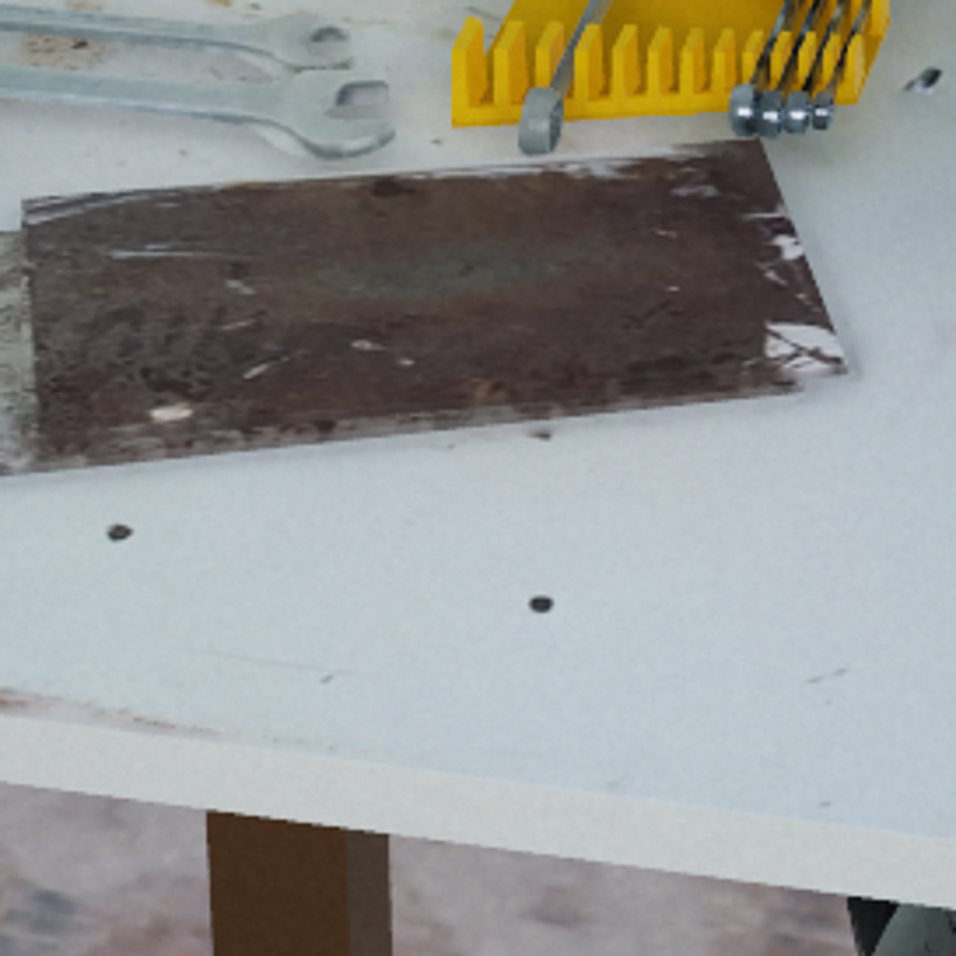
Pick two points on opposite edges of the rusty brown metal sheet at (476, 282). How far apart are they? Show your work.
True size ≈ 19.4 cm
Endpoints: (21, 323), (804, 254)
Size in the image = √((804 − 21)² + (323 − 254)²) = 786 px
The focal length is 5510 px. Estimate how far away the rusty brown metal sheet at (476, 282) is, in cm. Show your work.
Distance from the camera = focal length × true size / size in the image = 5510 × 19.4 / 786 = 136.0 cm
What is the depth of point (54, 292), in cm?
135.3
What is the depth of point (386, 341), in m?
1.34
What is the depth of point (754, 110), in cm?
141.6
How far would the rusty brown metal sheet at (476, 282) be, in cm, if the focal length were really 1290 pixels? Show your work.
Distance from the camera = focal length × true size / size in the image = 1290 × 19.4 / 786 = 31.8 cm
